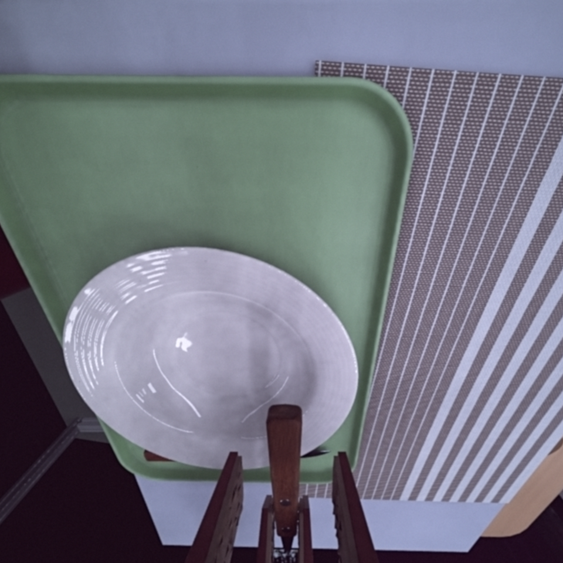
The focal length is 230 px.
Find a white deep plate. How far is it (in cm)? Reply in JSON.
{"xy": [192, 315], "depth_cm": 18.4}
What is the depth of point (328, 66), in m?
0.130
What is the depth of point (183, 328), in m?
0.191
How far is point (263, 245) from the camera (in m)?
0.169
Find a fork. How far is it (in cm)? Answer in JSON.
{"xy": [286, 482], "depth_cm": 11.8}
